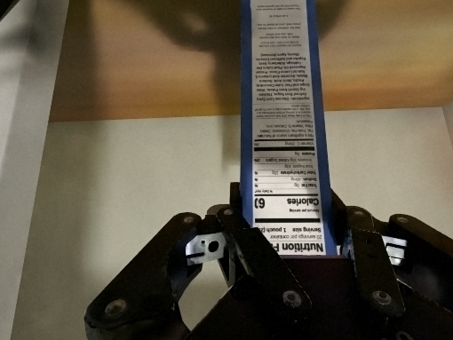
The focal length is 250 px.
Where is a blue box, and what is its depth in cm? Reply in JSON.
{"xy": [274, 129], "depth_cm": 15.0}
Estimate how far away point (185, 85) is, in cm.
33.6
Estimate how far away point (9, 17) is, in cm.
11.3
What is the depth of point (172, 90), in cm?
34.6
